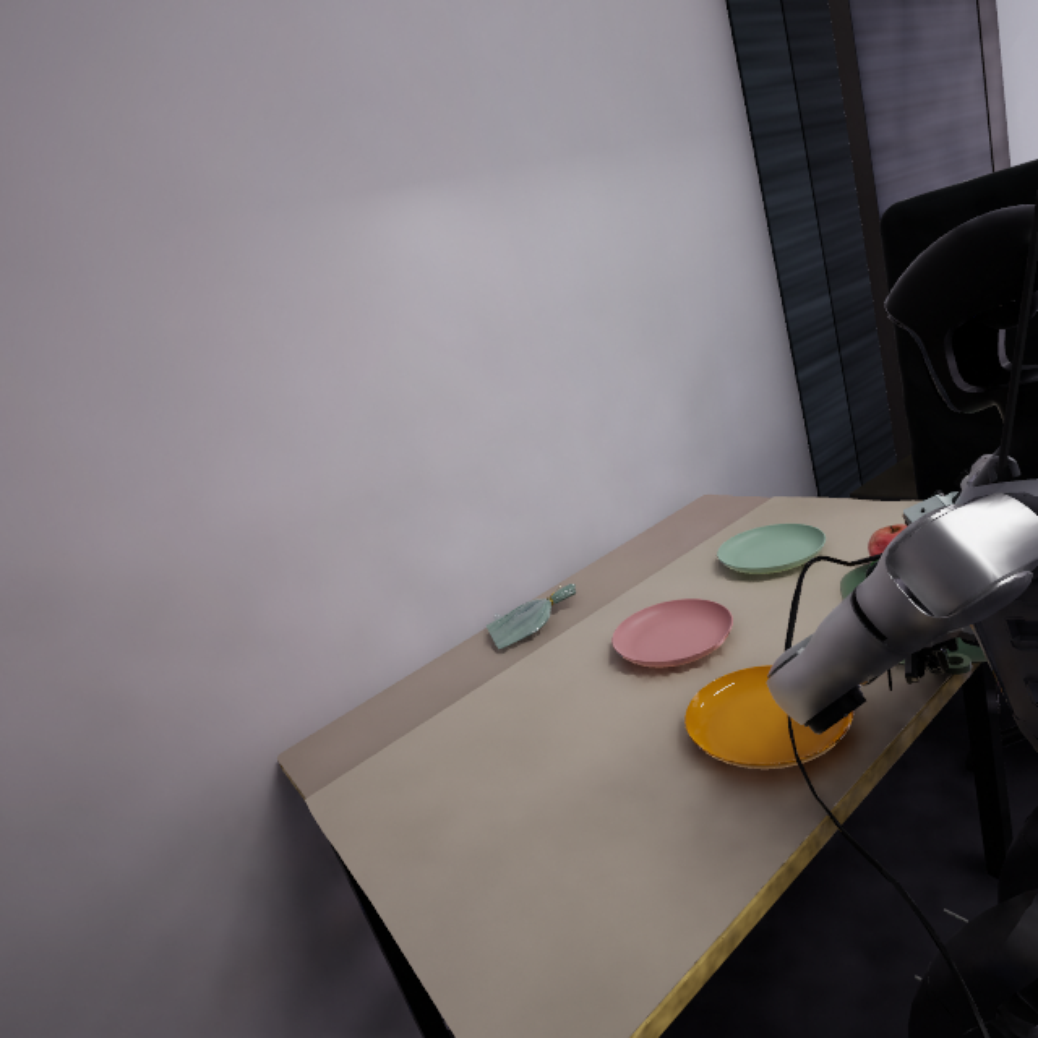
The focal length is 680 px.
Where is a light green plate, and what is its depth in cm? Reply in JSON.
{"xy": [776, 552], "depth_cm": 125.7}
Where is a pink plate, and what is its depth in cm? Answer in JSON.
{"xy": [646, 633], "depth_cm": 112.2}
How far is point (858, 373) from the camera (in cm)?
205.5
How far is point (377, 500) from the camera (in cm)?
120.3
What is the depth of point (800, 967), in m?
1.35
